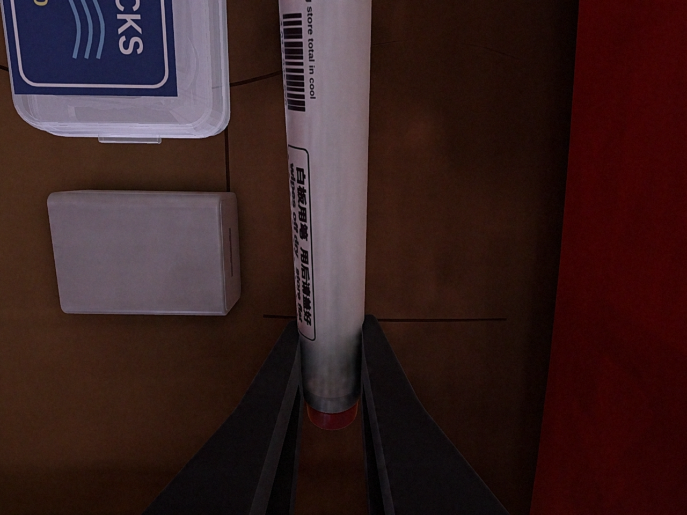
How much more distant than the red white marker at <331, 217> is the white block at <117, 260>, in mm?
35 millimetres
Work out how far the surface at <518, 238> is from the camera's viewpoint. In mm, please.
136 millimetres
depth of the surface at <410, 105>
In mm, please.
128 millimetres
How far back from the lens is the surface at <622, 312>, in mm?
97 millimetres
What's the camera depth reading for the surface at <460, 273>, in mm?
138 millimetres
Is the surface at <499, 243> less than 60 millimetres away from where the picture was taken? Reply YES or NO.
NO
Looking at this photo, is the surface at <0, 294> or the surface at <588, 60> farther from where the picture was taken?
the surface at <0, 294>
